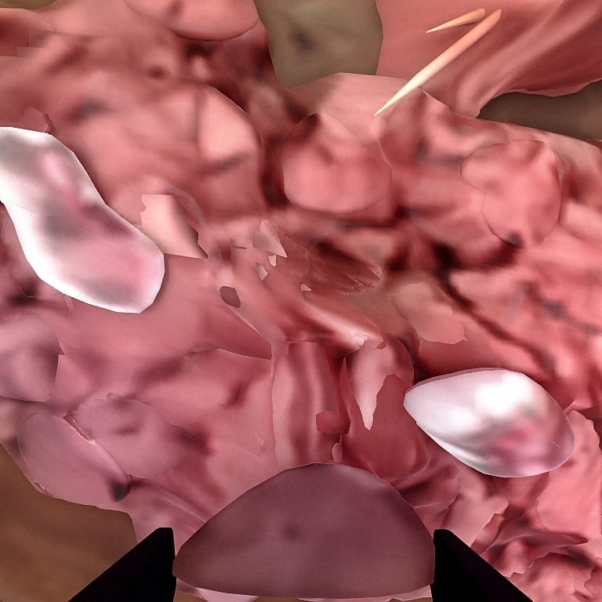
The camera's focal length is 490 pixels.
**Question:** Tell me whether the hand should shift up or down, as the wrist camera sees it, to point at the meat scrap near [52, 217].
(A) up
(B) down
**Answer:** (A)

**Question:** Advance the TCP 0.5 inches along its approach direction: would it remain short of the meat scrap near [52, 217]?
(A) Yes
(B) No
**Answer:** (A)

**Question:** Is the meat scrap near [52, 217] positioned to the left or right of the gripper in this frame?
(A) left
(B) right
**Answer:** (A)

